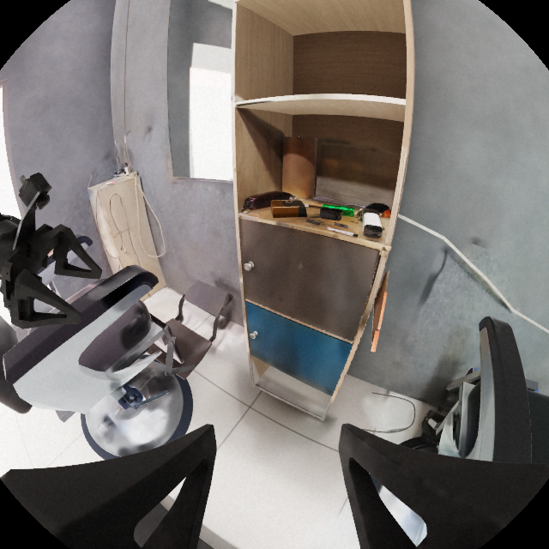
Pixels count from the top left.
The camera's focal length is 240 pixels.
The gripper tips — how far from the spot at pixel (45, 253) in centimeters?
29.5
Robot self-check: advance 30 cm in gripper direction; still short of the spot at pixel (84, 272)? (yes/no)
No
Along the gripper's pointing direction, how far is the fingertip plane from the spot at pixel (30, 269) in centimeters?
10.0
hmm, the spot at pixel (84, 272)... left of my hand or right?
left
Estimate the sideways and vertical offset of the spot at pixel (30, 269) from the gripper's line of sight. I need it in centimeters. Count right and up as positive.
-29.8, +6.9
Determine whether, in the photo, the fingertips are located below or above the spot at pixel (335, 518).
Above
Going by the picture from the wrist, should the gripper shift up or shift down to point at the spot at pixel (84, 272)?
up
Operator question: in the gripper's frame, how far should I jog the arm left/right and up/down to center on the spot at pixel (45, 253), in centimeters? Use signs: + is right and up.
-26.3, +8.7
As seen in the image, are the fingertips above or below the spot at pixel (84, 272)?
Below
